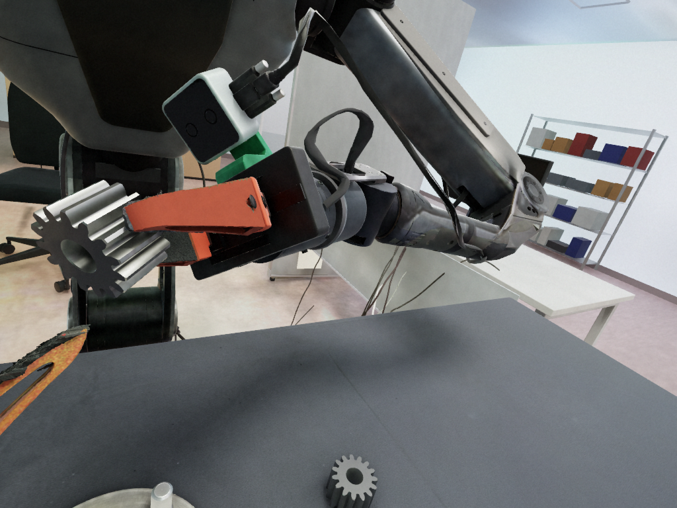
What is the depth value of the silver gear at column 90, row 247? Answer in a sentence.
The distance between the lens and the silver gear at column 90, row 247 is 5.1 inches.
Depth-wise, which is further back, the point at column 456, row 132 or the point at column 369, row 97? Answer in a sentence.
Of the point at column 456, row 132 and the point at column 369, row 97, the one farther from the camera is the point at column 456, row 132.
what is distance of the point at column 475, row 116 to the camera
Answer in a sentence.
The depth of the point at column 475, row 116 is 18.1 inches.
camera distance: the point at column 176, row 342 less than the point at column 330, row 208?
No.
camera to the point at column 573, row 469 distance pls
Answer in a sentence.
The camera sees the point at column 573, row 469 at a depth of 16.0 inches.
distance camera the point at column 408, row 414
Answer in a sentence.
The point at column 408, row 414 lies at roughly 16.9 inches from the camera.
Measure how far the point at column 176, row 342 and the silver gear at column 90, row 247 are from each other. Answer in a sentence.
The distance from the point at column 176, row 342 to the silver gear at column 90, row 247 is 14.3 inches.
